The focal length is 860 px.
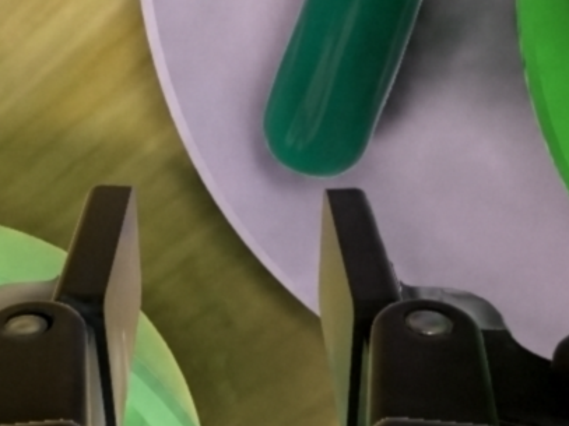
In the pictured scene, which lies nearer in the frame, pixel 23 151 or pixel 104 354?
pixel 104 354

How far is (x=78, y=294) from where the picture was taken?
0.336ft

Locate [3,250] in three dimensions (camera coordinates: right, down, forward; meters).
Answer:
(-0.064, 0.009, 0.193)

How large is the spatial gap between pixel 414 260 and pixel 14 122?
0.355 feet

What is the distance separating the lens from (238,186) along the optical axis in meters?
0.203

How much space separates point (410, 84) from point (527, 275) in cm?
6.2

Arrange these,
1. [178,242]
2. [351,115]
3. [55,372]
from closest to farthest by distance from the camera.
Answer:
1. [55,372]
2. [351,115]
3. [178,242]

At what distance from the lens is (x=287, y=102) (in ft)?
0.595

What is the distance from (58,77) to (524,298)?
133 millimetres

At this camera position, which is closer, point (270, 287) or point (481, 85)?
point (481, 85)

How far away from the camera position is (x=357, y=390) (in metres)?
0.108

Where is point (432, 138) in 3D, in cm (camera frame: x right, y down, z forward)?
(3.6, -1.8, 20.9)

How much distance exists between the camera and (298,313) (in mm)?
240

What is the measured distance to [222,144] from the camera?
7.83 inches

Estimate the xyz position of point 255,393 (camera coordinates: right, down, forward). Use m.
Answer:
(-0.009, 0.054, 0.256)

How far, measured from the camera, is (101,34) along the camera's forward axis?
7.95 inches

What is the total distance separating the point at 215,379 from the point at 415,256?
0.073 m

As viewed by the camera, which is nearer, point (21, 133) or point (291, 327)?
point (21, 133)

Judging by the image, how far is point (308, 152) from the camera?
0.599ft

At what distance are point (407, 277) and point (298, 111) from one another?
65mm

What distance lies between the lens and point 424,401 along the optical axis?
83mm

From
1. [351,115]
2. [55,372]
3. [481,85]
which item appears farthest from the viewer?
[481,85]

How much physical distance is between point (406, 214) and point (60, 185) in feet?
0.295
